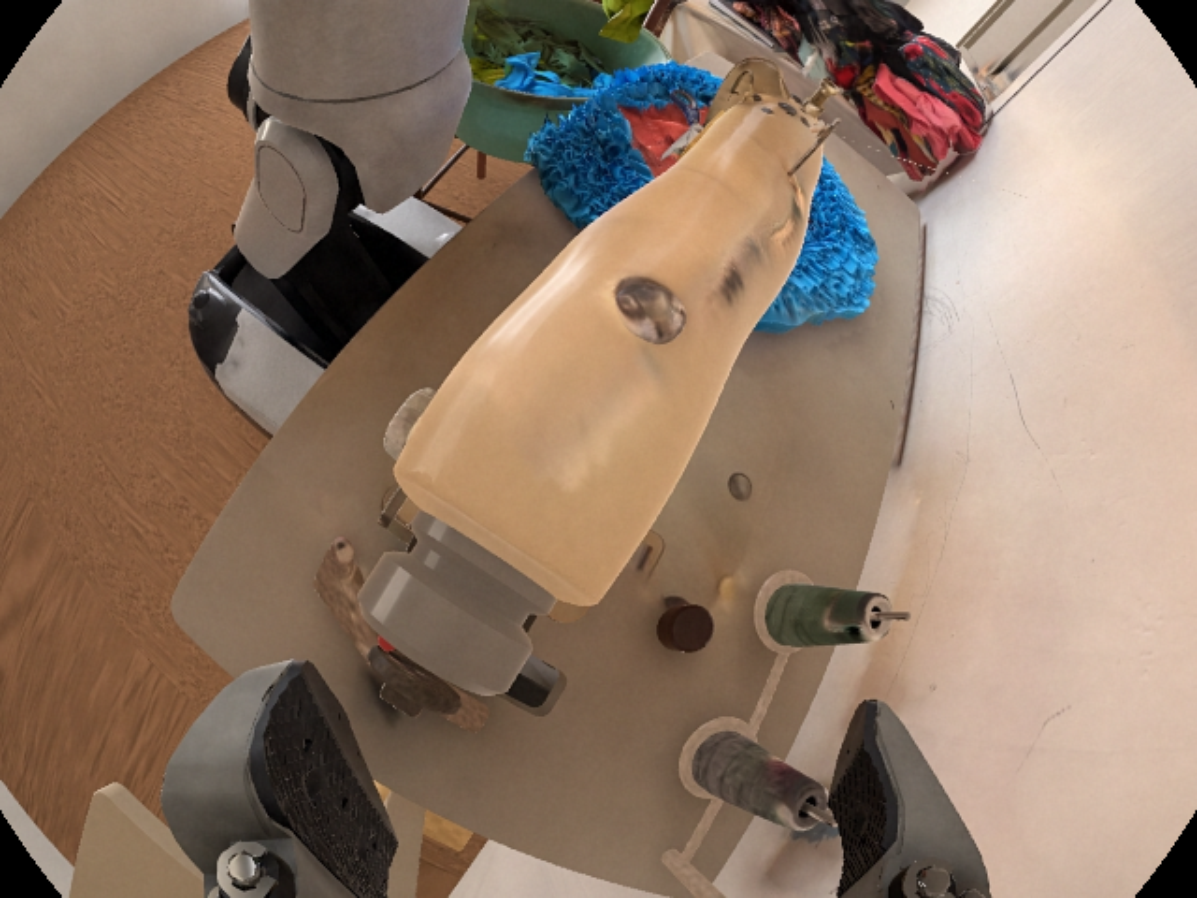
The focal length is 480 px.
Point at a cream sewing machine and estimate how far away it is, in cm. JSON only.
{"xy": [489, 461], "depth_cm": 15.5}
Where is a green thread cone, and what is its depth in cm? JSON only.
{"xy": [835, 607], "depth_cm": 31.1}
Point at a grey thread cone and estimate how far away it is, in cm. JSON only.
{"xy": [739, 767], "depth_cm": 27.9}
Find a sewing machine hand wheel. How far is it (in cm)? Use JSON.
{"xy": [466, 592], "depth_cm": 16.5}
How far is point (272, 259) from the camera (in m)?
0.615
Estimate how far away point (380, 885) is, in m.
0.062
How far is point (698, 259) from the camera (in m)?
0.203
